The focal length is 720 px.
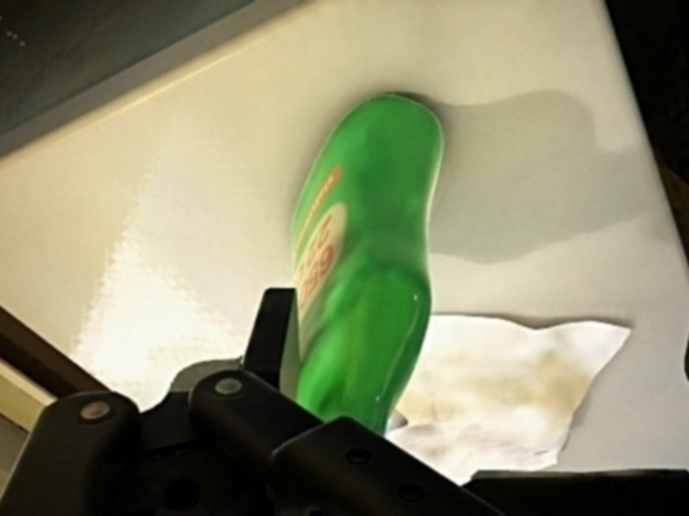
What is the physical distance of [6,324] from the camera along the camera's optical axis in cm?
48.2

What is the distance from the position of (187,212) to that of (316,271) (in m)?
0.127

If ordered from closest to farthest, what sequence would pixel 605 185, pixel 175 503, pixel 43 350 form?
pixel 175 503 < pixel 605 185 < pixel 43 350

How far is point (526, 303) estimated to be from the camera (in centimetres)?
43.2

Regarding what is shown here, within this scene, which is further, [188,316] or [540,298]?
[188,316]

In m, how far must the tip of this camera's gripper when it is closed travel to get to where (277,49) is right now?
0.197

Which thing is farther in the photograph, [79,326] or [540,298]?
[79,326]

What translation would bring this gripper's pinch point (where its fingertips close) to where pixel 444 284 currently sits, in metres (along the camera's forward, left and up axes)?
(0.257, -0.027, -0.006)

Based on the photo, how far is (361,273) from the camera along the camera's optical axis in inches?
10.45

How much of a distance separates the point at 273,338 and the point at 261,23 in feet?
0.750

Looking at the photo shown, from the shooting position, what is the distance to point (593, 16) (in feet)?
0.989

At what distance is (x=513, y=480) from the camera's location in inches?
3.73

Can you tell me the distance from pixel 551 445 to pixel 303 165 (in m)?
0.268

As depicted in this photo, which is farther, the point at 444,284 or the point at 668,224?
the point at 444,284

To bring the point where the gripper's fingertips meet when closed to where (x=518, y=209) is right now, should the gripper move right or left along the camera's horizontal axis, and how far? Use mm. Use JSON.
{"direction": "right", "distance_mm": 60}

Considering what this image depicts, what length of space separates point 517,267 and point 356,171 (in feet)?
0.466

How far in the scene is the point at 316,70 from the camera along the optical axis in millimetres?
330

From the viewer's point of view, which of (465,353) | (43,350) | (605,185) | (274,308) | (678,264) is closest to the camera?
(274,308)

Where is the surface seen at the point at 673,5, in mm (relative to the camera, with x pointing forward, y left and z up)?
(1231, -572, 440)

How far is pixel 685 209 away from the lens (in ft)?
3.800

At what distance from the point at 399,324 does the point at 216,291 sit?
208 millimetres

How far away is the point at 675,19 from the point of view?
124.9 cm

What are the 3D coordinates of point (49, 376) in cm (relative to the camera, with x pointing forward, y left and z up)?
(52.2, 21.2, -8.5)

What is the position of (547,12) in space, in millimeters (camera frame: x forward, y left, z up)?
(302, -86, 104)

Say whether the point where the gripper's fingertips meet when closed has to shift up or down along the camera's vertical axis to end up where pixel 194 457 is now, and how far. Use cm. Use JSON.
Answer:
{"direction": "down", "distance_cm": 1.9}

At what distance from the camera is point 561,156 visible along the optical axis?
354 millimetres

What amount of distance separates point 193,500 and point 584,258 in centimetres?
33.5
